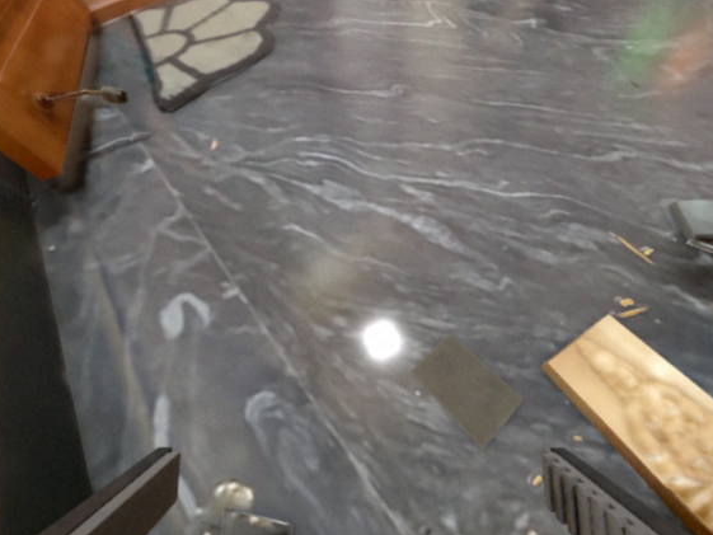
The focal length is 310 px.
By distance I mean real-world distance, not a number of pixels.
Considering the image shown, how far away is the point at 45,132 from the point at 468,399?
993mm

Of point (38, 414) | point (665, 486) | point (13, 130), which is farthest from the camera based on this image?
point (13, 130)

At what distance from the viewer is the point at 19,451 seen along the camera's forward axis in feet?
1.08

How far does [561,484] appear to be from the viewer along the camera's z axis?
0.07 meters

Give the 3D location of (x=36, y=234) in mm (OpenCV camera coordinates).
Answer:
(-627, -69, 598)

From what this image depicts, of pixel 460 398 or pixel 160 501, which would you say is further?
pixel 460 398

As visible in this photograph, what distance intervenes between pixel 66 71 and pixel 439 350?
48.24 inches

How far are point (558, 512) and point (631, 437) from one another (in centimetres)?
33.0

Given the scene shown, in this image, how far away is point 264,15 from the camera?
37.67 inches

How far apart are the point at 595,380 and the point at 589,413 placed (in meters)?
0.03

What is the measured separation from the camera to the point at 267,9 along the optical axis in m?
0.98

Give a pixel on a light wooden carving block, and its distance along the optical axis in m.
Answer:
[656, 402], 0.303 m

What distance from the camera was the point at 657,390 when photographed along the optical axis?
30.8 cm

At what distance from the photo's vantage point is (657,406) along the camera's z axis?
11.87 inches

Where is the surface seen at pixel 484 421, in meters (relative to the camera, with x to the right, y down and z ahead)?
(0.141, 0.166, 0.343)

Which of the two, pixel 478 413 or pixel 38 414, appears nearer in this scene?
pixel 478 413

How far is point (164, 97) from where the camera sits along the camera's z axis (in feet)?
2.58

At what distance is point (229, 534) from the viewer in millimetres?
306
